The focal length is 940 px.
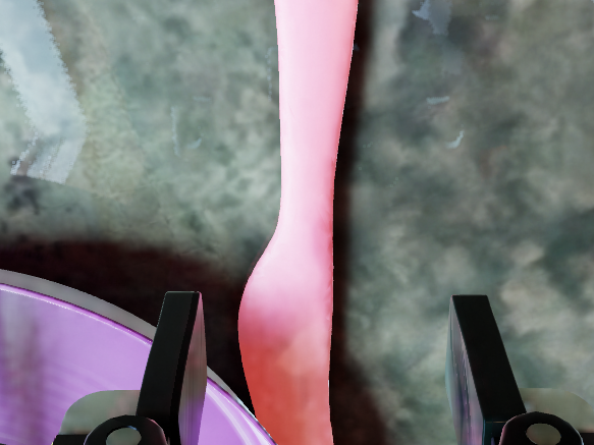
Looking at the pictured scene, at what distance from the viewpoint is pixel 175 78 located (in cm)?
19.7

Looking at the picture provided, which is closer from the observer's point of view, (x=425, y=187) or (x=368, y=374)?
(x=425, y=187)

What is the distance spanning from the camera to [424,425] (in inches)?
9.50

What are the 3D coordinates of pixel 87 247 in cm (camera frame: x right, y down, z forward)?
(-4.8, 0.6, 21.7)

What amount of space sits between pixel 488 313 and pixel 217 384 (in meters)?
0.065

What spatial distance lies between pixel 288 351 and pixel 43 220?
0.211ft

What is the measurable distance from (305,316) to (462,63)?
68 mm

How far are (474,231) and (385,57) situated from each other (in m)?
0.047

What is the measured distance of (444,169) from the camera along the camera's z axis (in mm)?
206

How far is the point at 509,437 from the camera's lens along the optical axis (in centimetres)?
13.8

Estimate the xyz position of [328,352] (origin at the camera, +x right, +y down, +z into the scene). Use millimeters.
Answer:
(8, 31, 224)

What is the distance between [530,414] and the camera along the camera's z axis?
14.3cm

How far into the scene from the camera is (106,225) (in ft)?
0.702

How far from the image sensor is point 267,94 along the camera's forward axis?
0.198m

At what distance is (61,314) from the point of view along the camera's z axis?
0.222 metres

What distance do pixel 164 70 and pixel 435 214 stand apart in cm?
6.8

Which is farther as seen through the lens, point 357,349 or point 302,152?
point 357,349

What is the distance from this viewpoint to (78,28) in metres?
0.192

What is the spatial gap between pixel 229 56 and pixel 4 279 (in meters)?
0.067

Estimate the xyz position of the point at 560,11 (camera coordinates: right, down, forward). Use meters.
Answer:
(0.053, -0.043, 0.189)

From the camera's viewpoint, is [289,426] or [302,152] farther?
[289,426]
